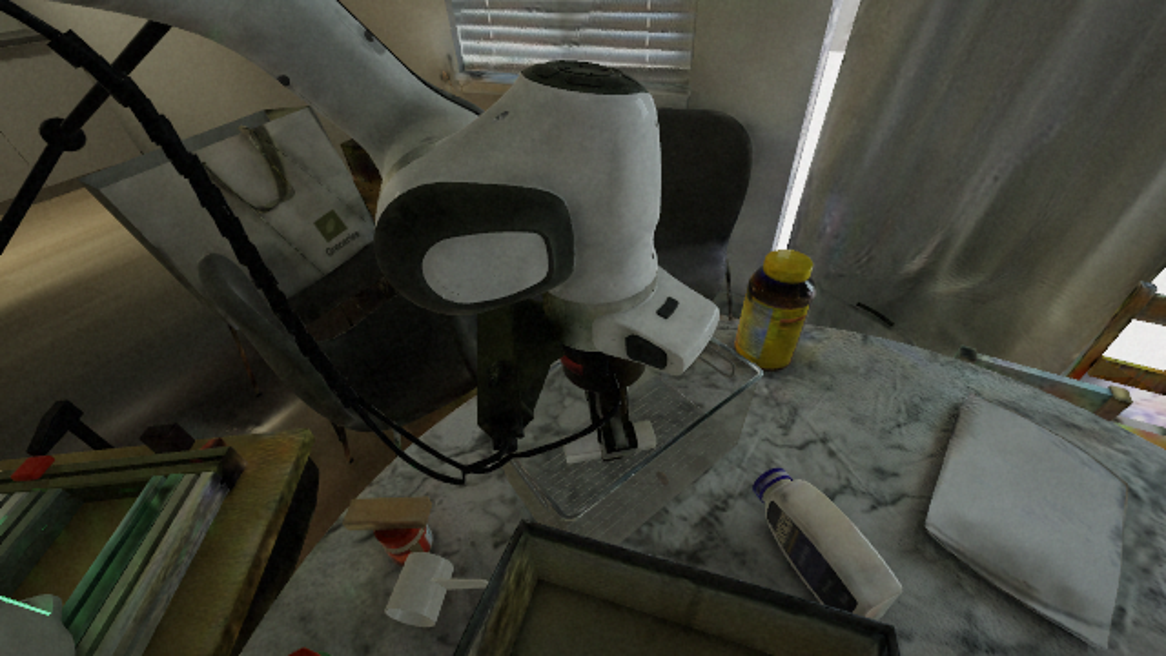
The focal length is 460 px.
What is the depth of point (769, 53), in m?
1.269
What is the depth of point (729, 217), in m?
1.428
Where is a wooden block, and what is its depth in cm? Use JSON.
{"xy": [374, 520], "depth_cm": 42.6}
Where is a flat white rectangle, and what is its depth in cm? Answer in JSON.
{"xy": [1026, 536], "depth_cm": 43.3}
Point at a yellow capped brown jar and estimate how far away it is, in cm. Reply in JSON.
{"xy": [782, 305], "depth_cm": 55.0}
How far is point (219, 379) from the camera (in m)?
1.744
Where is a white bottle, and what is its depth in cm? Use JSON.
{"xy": [862, 580], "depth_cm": 36.4}
